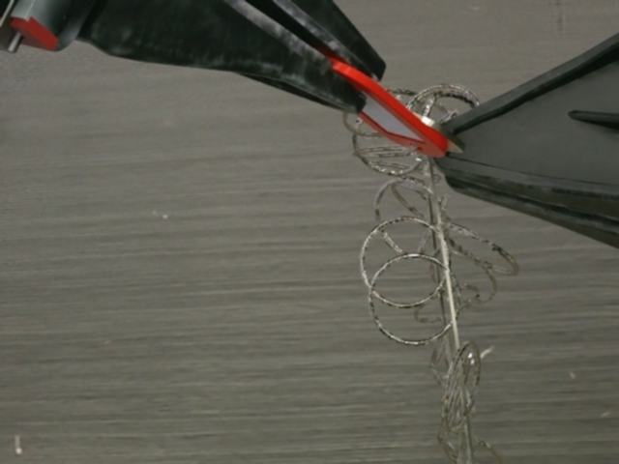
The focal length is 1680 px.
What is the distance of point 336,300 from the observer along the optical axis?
28.48 inches

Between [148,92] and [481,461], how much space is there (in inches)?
12.07

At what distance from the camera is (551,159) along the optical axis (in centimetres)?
41.8

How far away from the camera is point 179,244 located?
766 millimetres

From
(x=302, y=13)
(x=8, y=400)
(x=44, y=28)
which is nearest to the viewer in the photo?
(x=44, y=28)

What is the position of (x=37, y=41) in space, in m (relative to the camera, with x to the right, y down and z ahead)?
(-0.053, -0.037, 0.326)

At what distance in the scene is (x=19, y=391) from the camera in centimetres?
70.9

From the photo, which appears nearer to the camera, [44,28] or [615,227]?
[44,28]

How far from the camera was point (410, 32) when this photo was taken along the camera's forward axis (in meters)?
0.867

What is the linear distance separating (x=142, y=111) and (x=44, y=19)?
52.5 centimetres

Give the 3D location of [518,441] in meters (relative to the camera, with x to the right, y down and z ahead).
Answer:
(0.081, 0.081, 0.649)

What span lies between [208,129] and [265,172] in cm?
4.9

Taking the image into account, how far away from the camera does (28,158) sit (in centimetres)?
83.2

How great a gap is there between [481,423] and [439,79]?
230 mm

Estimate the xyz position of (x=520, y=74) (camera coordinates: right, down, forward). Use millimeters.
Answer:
(104, -77, 826)

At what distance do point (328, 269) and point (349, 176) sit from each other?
0.064 meters

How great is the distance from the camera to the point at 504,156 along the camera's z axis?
422mm

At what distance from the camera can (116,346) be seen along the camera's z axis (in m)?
0.721

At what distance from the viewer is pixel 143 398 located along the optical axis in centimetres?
69.5

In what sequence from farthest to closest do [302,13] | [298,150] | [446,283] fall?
[298,150]
[446,283]
[302,13]

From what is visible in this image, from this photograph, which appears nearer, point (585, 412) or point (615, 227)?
point (615, 227)

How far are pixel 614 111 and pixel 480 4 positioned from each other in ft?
1.534

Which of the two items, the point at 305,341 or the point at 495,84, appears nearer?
the point at 305,341
